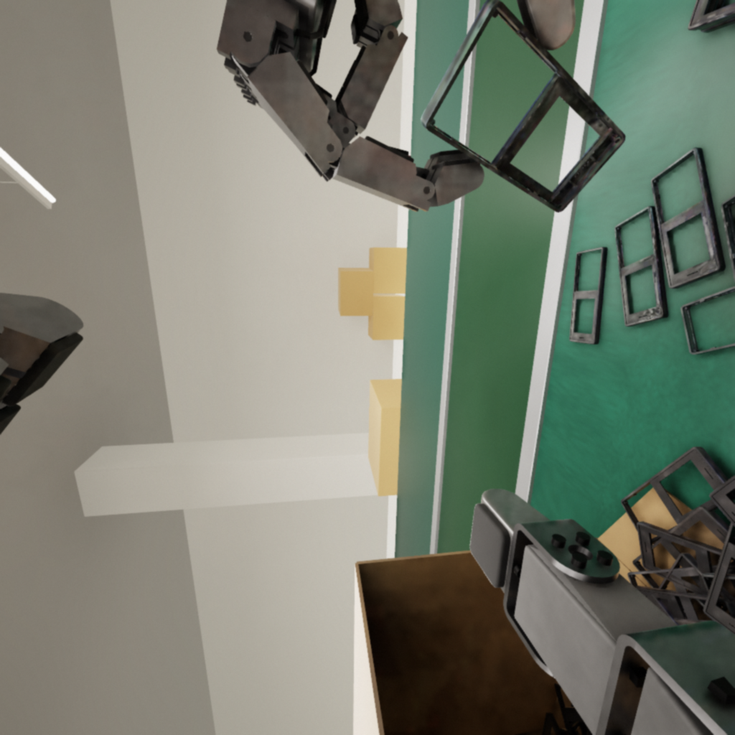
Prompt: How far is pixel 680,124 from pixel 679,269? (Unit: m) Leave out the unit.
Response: 0.147

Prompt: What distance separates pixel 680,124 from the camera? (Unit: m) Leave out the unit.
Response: 0.387

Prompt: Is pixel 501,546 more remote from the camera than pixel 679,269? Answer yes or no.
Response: No.

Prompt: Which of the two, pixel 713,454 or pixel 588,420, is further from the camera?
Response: pixel 588,420

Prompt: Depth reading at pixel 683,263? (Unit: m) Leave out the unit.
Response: 0.387

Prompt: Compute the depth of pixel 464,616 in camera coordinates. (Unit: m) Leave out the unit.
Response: 0.520

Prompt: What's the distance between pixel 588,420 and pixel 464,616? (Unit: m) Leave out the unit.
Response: 0.321

